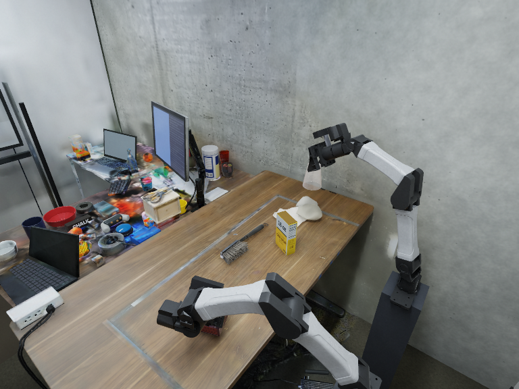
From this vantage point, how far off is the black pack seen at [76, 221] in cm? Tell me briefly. Somewhere near 159 centimeters.
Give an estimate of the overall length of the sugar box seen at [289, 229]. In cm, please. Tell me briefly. Estimated 18 centimeters.
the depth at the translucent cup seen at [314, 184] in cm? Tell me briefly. Close to 133 centimeters.
